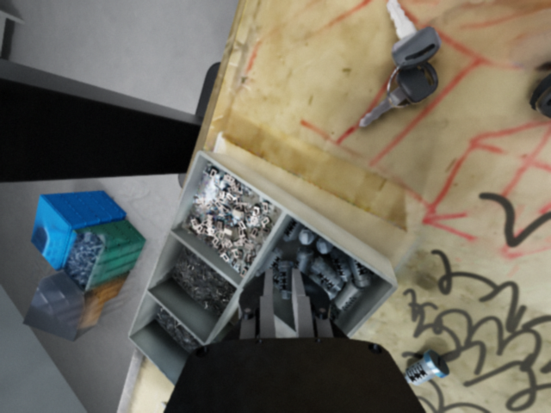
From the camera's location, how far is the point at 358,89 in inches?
6.48

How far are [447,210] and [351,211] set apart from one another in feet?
0.213

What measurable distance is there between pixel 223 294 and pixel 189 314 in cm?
4.3

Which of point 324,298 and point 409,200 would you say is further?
point 409,200

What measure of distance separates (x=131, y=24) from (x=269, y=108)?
1.656m

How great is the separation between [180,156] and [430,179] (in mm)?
587

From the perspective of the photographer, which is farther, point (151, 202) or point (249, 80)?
point (151, 202)

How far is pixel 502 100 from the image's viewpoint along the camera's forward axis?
5.39 inches

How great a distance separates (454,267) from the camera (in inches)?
6.38

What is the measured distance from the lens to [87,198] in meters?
1.477

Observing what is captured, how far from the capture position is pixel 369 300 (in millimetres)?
157

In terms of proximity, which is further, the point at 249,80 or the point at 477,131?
the point at 249,80

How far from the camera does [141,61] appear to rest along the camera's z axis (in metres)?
1.282

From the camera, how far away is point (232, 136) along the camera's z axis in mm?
211

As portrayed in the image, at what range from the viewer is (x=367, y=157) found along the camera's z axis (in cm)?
17.1

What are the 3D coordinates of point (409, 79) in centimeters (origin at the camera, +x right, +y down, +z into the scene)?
(8.8, -8.4, 14.5)

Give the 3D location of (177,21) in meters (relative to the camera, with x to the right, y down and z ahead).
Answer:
(-0.511, -0.965, 1.149)
